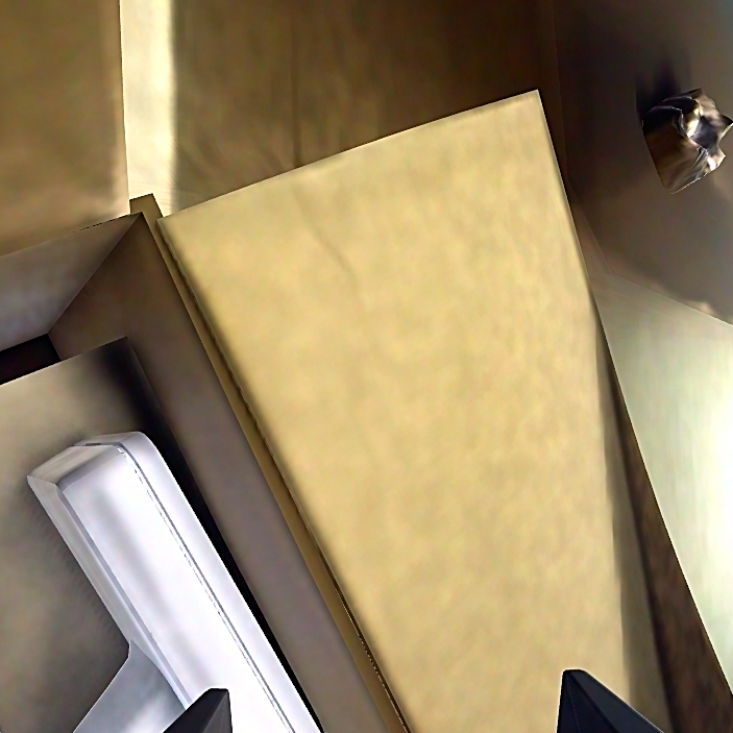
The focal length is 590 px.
Q1. How far is pixel (633,261) from pixel (638,475)?
Options: 95.6 centimetres | 135.7 centimetres | 192.6 centimetres
A1. 95.6 centimetres

Q2. how far away is pixel (340,511) from the camera in this shot
Options: 10.9 centimetres | 30.0 centimetres | 15.3 centimetres | 21.4 centimetres
A2. 21.4 centimetres

Q3. Give an estimate of the distance between pixel (340,511) and pixel (494,451).
Options: 7.7 centimetres | 4.5 centimetres
A3. 7.7 centimetres

Q4. How much extra depth does pixel (633,261) have over pixel (638,475)?
Options: 179.0 centimetres | 83.5 centimetres | 122.2 centimetres | 57.0 centimetres
A4. 83.5 centimetres

Q5. Which is nearer to the camera, would you say: pixel (494,451) or pixel (298,204)?
Options: pixel (494,451) | pixel (298,204)
A5. pixel (298,204)

Q6. What's the depth to pixel (129,361)?
Options: 16.0 centimetres | 26.3 centimetres
A6. 26.3 centimetres

Q7. Along the viewing direction, how far away is pixel (187,392)?
Options: 8.0 centimetres | 13.6 centimetres | 22.9 centimetres | 38.7 centimetres
A7. 22.9 centimetres

